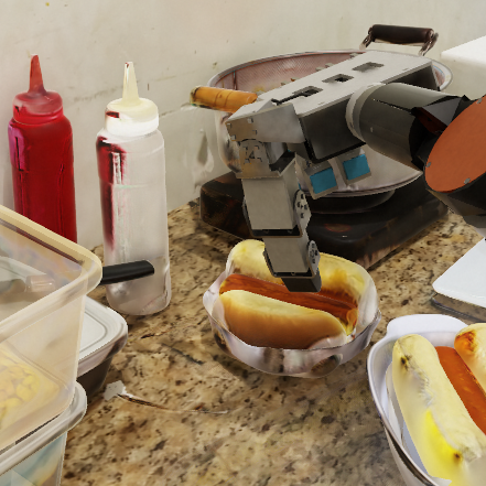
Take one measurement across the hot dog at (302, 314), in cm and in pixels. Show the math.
Physical size ≈ 15.6 cm
Endpoints: (204, 295), (374, 328)
Apparent size = √((374 − 204)² + (328 − 295)²) = 173 px
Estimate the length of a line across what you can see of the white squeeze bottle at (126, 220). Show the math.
Physical size ≈ 6.2 cm
Endpoints: (101, 222), (167, 218)
Apparent size = √((167 − 101)² + (222 − 218)²) = 66 px
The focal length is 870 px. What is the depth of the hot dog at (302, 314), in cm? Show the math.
Distance = focal length × physical size ÷ apparent size = 870 × 15.6 ÷ 173 = 78.5 cm
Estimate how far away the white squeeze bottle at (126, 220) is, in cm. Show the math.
Distance = focal length × physical size ÷ apparent size = 870 × 6.2 ÷ 66 = 81.7 cm
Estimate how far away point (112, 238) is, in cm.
81.3
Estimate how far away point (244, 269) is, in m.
0.81
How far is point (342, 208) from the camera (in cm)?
93.5
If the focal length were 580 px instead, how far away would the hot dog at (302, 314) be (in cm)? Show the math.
Distance = focal length × physical size ÷ apparent size = 580 × 15.6 ÷ 173 = 52.3 cm
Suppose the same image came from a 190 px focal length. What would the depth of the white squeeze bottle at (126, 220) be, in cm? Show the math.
Distance = focal length × physical size ÷ apparent size = 190 × 6.2 ÷ 66 = 17.8 cm
